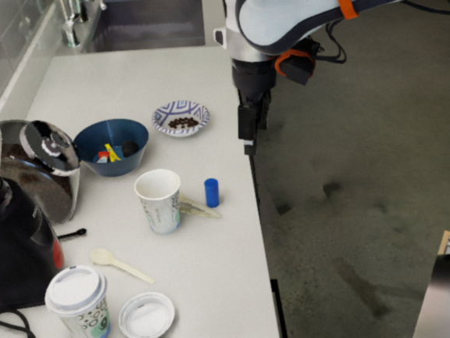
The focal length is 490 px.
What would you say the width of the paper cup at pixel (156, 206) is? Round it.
About 7 cm across.

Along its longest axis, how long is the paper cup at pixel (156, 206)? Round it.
Probably 13 cm.

